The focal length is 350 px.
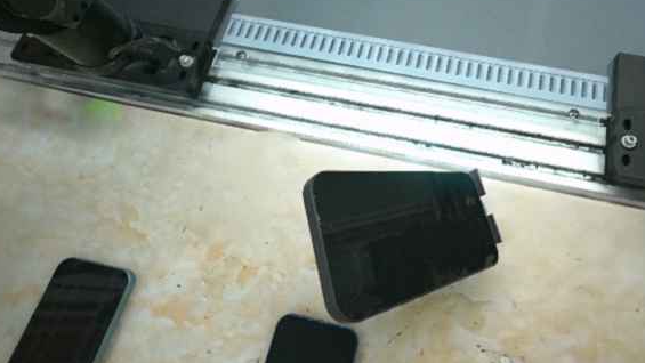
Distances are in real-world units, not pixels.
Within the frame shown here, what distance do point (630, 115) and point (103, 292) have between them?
19.64 inches

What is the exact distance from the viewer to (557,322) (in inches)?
10.23

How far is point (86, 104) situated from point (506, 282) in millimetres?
464

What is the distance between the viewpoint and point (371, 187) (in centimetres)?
18.7

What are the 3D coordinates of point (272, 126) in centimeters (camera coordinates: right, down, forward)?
(-4.1, -6.0, 38.6)

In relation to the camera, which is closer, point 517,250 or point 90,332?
point 517,250

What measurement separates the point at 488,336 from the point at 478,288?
0.127 ft

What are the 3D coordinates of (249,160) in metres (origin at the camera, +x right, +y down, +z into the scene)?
(-0.061, -0.023, 0.375)

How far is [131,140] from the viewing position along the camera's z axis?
1.362 feet

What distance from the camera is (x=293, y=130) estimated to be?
37.8 centimetres

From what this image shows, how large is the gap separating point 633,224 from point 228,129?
1.322ft

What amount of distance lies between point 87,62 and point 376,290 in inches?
14.75

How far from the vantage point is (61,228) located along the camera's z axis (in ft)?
1.335

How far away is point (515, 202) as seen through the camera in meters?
0.292

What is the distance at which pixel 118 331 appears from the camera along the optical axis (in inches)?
14.33

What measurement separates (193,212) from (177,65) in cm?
15.0

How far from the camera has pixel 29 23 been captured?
0.328 meters

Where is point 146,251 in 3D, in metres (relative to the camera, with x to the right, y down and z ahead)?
(-0.148, 0.063, 0.378)

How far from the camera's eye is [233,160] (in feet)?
1.247

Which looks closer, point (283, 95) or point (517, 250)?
point (517, 250)
